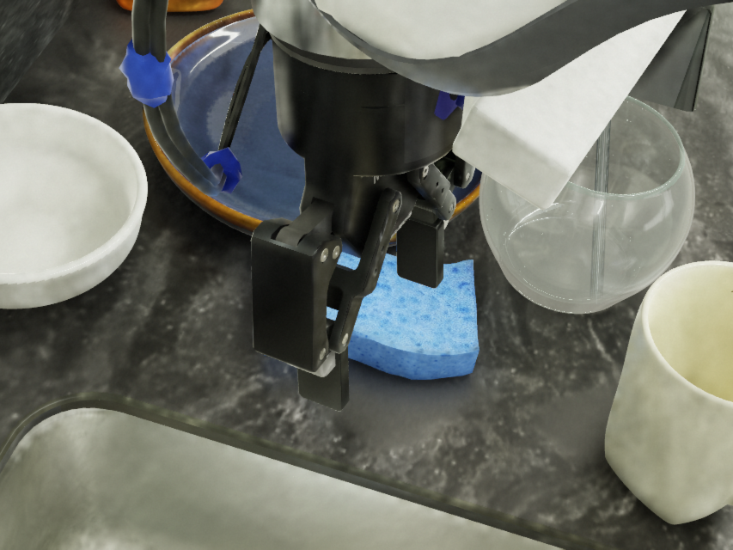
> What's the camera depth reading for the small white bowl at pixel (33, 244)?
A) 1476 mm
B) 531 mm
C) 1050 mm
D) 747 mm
D
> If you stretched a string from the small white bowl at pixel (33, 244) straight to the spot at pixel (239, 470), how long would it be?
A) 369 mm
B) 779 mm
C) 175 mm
C
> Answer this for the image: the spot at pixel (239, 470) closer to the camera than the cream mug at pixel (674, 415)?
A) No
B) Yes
A
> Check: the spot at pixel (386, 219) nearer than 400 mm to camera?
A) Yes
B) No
B
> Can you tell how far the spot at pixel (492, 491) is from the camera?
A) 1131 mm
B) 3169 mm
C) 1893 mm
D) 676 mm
D
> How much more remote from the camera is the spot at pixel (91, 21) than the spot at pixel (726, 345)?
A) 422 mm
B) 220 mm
B
